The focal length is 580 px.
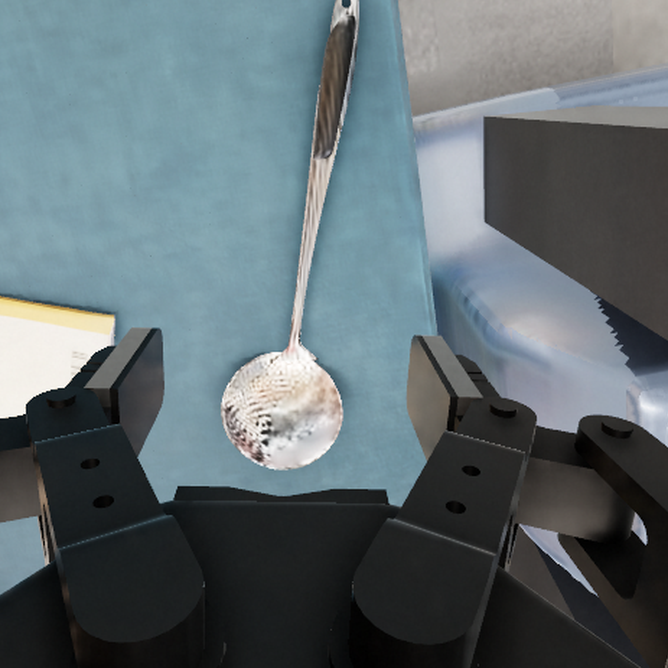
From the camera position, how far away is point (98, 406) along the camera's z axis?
0.104 metres

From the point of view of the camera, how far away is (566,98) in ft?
2.483

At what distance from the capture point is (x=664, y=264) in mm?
401

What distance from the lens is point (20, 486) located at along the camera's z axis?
101 mm

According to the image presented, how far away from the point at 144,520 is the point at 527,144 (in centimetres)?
62.9

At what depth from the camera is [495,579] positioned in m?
0.073

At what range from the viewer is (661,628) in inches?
3.48

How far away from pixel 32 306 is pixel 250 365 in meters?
0.139

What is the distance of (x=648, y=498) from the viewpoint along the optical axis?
0.294ft

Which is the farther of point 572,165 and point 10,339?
point 572,165

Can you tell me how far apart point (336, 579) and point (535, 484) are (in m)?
0.051

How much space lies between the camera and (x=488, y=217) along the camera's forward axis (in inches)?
30.51

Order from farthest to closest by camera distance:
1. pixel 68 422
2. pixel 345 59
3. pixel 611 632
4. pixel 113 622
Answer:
pixel 611 632 → pixel 345 59 → pixel 68 422 → pixel 113 622

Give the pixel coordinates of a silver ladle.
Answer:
(277, 422)

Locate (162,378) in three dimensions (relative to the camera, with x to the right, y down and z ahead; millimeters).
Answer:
(-45, 11, 151)

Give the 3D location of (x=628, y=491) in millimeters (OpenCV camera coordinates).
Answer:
(45, 24, 94)

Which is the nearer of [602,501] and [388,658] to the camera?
[388,658]
